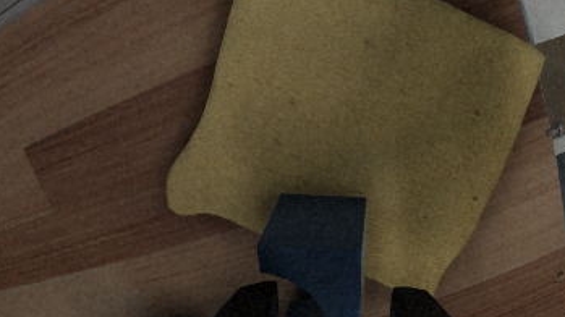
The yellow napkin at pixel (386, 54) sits 8 centimeters from the gripper's fingertips.
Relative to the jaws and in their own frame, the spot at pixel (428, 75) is 3 centimeters right, 7 centimeters up and 2 centimeters forward.
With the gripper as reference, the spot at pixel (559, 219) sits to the right.
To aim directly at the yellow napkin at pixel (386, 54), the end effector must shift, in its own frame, up.
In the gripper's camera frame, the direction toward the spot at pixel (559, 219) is up.
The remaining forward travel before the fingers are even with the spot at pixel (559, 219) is 3 centimeters.
